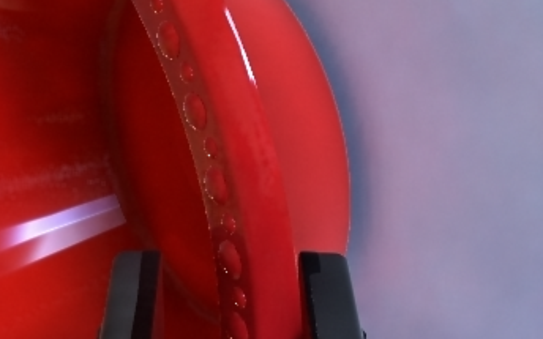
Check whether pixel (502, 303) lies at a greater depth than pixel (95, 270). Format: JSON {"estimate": false}
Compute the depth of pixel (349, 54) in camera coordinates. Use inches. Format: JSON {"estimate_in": 9.4}
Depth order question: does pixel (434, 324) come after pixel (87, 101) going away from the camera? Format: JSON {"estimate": false}
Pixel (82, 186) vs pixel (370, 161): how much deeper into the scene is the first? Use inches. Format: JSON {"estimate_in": 2.5}
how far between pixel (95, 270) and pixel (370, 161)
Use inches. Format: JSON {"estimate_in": 3.3}
